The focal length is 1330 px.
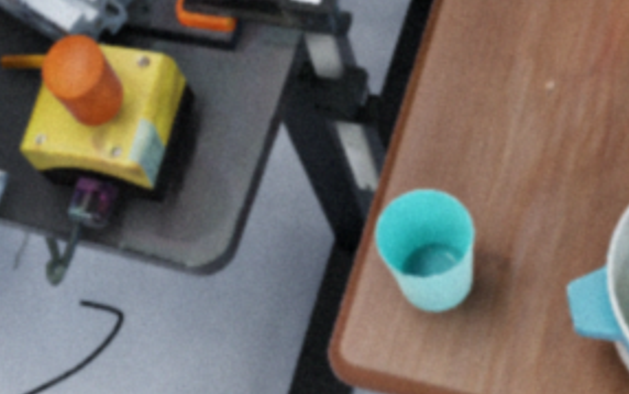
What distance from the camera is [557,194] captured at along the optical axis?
2.443 ft

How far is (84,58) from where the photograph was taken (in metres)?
0.716

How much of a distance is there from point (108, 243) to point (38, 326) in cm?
83.8

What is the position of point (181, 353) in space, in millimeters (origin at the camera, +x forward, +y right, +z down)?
(1545, -156, 183)

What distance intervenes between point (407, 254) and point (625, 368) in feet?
0.417

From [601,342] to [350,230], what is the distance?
2.408ft

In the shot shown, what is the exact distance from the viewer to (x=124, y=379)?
1.542 metres

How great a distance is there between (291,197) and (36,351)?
0.360 metres

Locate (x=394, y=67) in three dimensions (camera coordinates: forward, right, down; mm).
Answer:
(1590, 93, -153)

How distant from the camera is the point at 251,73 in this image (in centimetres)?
81.5

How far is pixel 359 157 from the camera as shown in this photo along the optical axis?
0.962 m

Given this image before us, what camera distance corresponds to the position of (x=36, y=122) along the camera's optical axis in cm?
76.4

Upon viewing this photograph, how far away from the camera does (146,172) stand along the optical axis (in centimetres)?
75.6

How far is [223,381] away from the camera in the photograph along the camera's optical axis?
1.523 m
